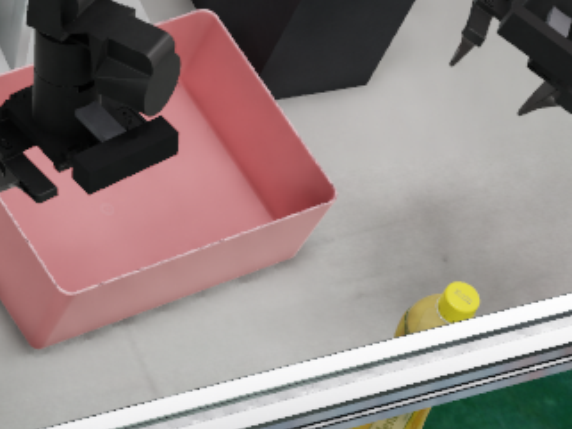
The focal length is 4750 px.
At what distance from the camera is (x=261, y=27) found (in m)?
4.524

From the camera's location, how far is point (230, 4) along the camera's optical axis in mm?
4568

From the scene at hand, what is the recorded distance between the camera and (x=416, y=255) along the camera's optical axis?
4543 millimetres

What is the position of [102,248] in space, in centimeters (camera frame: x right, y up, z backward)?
(-17.1, -3.2, -441.7)

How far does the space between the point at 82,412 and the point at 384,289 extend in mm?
360

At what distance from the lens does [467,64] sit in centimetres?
470.9

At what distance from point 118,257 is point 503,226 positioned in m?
0.411

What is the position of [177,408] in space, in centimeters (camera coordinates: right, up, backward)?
(-7.1, -12.7, -309.4)

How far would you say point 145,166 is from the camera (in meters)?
3.930

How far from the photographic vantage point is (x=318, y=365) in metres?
3.153

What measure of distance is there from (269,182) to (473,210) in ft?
0.736

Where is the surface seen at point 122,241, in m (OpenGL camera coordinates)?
(-0.153, -0.025, -4.430)

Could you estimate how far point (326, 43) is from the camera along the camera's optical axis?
4.542 metres

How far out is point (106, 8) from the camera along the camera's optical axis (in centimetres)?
389.8

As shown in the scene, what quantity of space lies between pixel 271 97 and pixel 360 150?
0.168 meters

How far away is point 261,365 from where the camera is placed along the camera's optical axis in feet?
14.445
